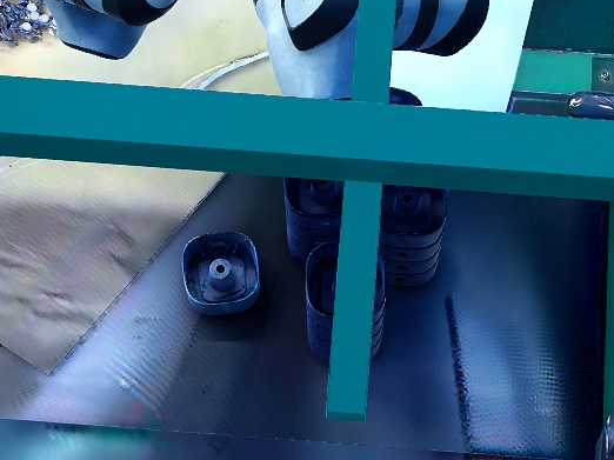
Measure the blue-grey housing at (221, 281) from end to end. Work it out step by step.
Physical span ≈ 8.8 cm
Endpoints: (215, 233), (226, 313)
Span in pixels = √((226 − 215)² + (313 − 233)²) = 81 px
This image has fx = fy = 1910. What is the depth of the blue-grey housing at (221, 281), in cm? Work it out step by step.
Distance from the camera = focal length × physical span ÷ span in pixels = 1910 × 8.8 ÷ 81 = 207.5 cm
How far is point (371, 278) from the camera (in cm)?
122.0
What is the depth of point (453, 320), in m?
2.080
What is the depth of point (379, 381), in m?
2.055
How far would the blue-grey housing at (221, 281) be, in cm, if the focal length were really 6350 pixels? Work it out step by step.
Distance from the camera = focal length × physical span ÷ span in pixels = 6350 × 8.8 ÷ 81 = 689.9 cm
